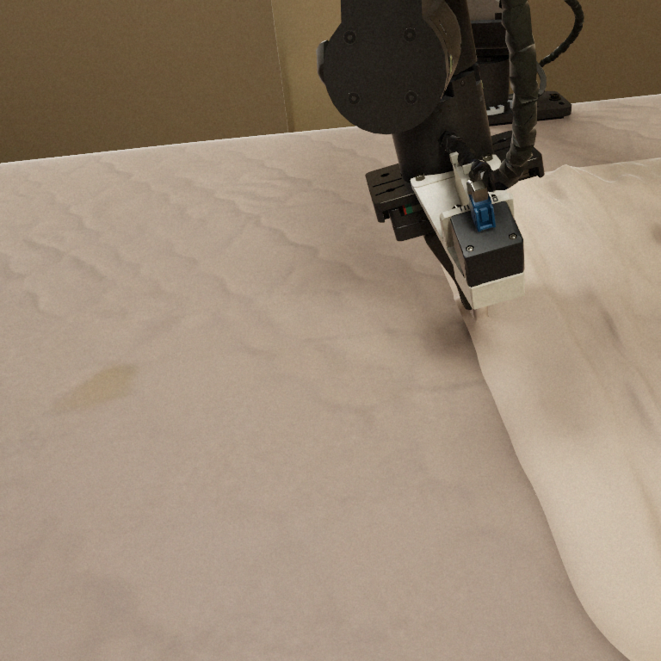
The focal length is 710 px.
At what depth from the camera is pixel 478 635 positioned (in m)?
0.31

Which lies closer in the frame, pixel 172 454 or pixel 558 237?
pixel 172 454

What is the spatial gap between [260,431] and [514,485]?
0.496 feet

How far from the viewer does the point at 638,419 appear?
1.265 ft

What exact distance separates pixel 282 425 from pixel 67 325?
0.726ft

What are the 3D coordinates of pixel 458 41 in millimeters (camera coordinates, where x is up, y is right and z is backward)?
(141, 62, -347)

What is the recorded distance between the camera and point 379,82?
1.063ft

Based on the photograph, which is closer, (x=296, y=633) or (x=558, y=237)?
(x=296, y=633)

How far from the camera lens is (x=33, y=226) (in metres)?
0.72

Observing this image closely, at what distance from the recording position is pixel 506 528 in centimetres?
35.4

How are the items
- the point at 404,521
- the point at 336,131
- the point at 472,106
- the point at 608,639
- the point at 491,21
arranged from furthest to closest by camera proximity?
the point at 336,131 → the point at 491,21 → the point at 472,106 → the point at 404,521 → the point at 608,639

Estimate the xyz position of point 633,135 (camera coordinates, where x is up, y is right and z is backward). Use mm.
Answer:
(210, 328, -770)

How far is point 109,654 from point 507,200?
28.4cm

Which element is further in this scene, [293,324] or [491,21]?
[491,21]

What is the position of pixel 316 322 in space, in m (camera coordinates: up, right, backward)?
(0.006, -0.010, -0.524)

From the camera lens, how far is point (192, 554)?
14.14 inches

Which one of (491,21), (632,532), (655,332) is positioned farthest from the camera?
(491,21)

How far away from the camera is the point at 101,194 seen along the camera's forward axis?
77.4cm

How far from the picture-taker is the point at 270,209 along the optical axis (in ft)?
2.29

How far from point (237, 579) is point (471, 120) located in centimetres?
27.5

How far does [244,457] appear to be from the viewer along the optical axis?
414 mm

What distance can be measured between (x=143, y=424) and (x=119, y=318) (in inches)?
5.42

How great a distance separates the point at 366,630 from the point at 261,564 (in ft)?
0.21
